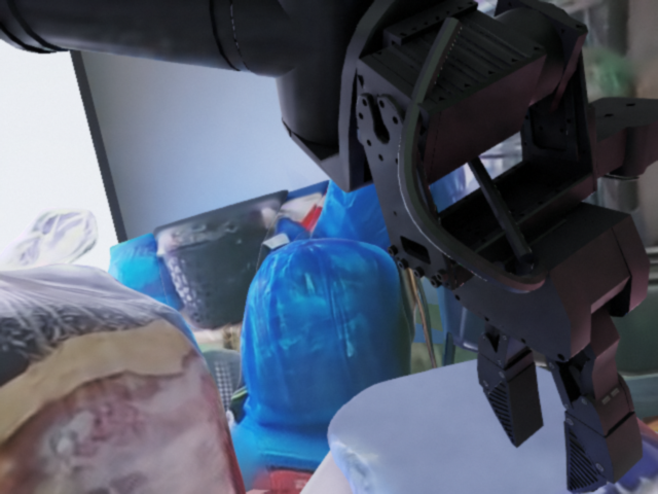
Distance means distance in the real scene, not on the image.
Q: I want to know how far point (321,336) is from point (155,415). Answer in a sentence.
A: I get 74.1 cm.
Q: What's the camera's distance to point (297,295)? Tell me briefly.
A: 115.5 cm, roughly.
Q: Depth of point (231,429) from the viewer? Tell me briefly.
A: Close to 116.7 cm.
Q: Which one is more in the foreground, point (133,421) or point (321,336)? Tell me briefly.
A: Point (133,421), I think.
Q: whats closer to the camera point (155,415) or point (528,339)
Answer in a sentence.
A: Point (528,339) is nearer the lens.
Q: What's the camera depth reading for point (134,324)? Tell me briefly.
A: Roughly 43.1 cm from the viewpoint.
